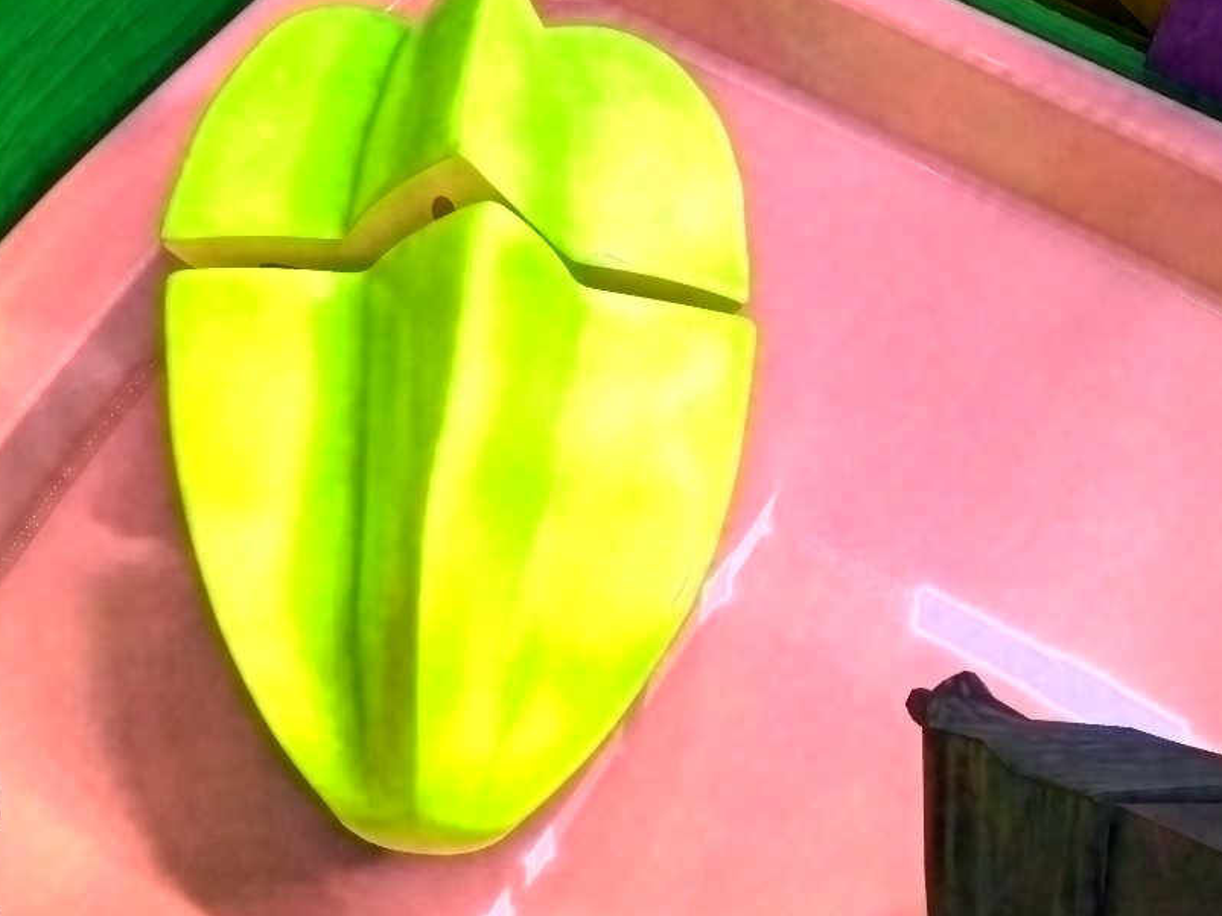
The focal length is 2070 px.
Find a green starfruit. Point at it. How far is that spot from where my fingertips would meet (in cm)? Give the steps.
Where the fingertips would meet: at (456, 771), depth ≈ 13.3 cm
Green starfruit: at (440, 583), depth ≈ 15.5 cm
Forward = object depth - fingertip depth = 15.5 - 13.3 = 2.2 cm
Right of the fingertips ≈ -0.2 cm
Down from the fingertips ≈ -1.2 cm
Straight-line distance = √(forward² + right² + down²) = √(2.2² + (-0.2)² + (-1.2)²) = 2.5 cm
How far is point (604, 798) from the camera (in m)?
0.186
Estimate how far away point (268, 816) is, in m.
0.185
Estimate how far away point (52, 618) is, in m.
0.194
